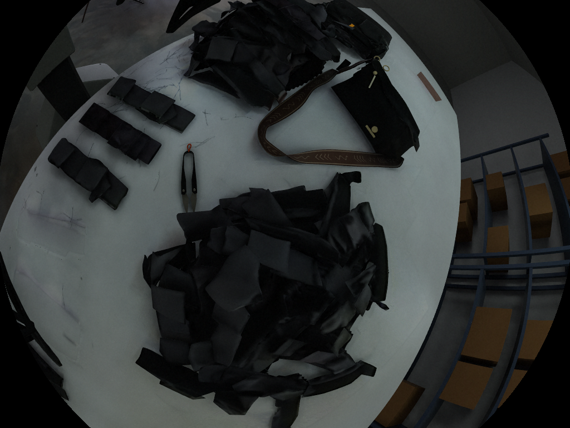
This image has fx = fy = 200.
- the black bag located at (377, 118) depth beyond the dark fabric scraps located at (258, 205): 13cm
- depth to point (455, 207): 76cm
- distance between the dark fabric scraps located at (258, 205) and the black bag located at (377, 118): 38cm
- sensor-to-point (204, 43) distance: 26cm
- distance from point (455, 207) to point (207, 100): 112cm
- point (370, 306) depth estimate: 41cm
